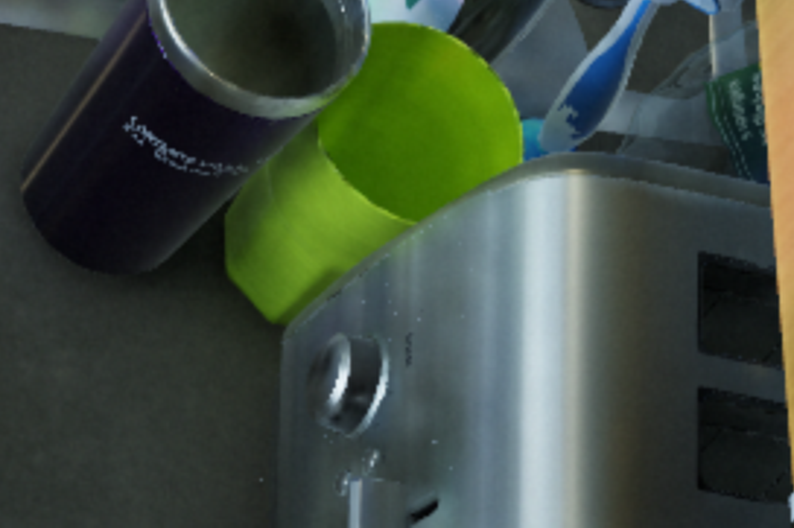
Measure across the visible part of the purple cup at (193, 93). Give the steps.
Physical span ≈ 7.7 cm
Endpoints: (117, 17), (265, 165)
Apparent span = √((265 - 117)² + (165 - 17)²) = 209 px
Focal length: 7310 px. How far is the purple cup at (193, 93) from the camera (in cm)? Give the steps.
Distance = focal length × physical span / apparent span = 7310 × 7.7 / 209 = 269.3 cm
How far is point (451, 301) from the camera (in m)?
2.607
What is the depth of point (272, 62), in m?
2.702
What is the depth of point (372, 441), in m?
2.618
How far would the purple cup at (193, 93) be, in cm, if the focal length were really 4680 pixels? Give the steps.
Distance = focal length × physical span / apparent span = 4680 × 7.7 / 209 = 172.4 cm
